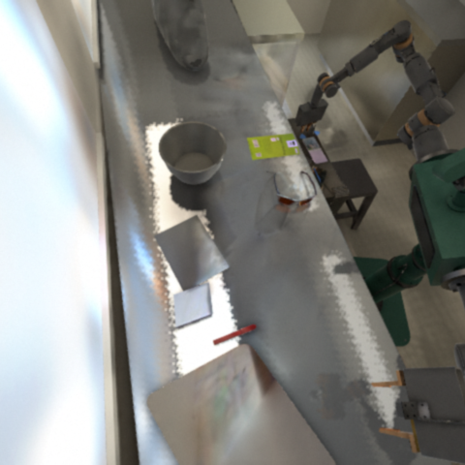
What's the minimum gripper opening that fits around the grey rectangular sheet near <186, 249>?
That'd be about 6.3 inches.

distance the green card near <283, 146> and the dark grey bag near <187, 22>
Best guess: 28.2 inches.

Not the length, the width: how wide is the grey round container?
I'd estimate 8.9 inches.

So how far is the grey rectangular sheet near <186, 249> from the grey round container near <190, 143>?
Close to 16.4 inches.

